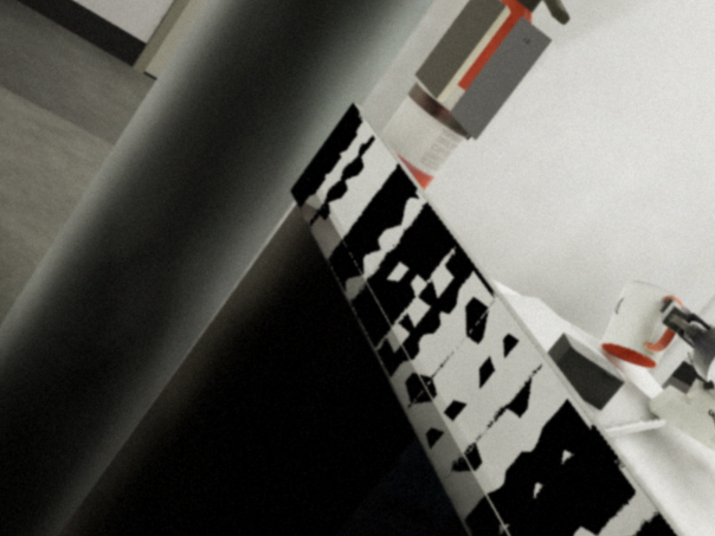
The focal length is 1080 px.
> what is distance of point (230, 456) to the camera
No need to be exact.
4 feet
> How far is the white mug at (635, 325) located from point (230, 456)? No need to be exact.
2 feet
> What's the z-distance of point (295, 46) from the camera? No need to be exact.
5 feet
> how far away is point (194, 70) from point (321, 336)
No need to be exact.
3 feet
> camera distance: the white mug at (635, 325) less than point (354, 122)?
No
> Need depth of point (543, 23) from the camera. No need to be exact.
4 feet
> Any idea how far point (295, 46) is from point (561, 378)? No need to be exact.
3 feet
